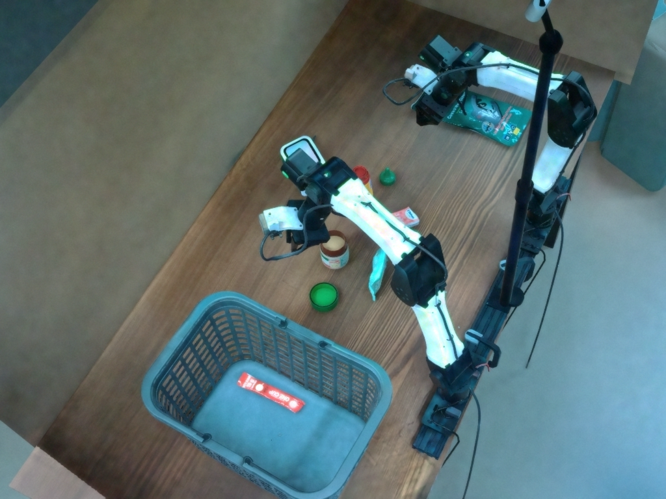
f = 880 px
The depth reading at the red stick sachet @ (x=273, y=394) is 1.92m.
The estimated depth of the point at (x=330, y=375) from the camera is 1.80m.
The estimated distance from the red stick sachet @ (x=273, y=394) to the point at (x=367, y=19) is 1.19m.
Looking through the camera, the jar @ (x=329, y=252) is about 2.05m away.
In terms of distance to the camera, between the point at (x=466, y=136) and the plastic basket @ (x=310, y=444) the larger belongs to the point at (x=466, y=136).
